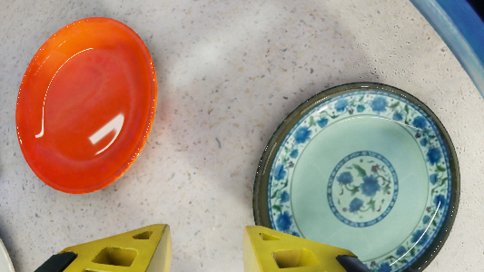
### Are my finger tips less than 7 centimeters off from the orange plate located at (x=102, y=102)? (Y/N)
N

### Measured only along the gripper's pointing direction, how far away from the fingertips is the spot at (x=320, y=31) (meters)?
It's 0.144 meters.

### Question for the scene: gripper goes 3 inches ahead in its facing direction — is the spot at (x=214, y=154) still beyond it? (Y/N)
Y

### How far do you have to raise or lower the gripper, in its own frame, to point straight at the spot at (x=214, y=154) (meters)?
Move the gripper 0.031 meters down.

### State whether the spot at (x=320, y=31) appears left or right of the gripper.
Going by the photo, right.

